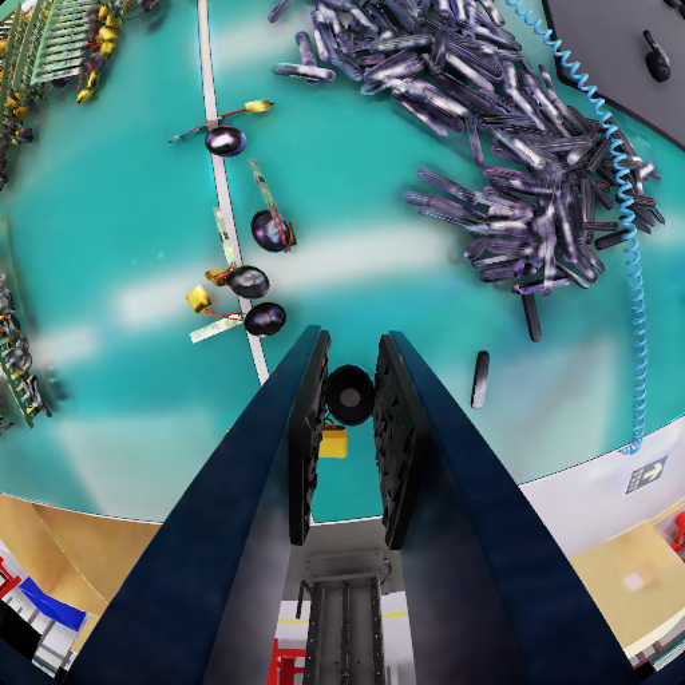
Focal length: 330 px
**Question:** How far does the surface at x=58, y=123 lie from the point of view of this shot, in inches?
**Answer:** Close to 4.3 in.

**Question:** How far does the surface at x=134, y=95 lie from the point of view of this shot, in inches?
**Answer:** Close to 4.3 in.

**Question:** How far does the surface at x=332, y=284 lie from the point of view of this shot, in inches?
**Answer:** Close to 5.2 in.

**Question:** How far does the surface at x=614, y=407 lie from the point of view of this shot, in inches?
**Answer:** Close to 5.7 in.

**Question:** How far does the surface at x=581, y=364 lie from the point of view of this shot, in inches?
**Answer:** Close to 5.5 in.

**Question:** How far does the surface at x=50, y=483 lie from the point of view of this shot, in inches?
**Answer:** Close to 6.7 in.

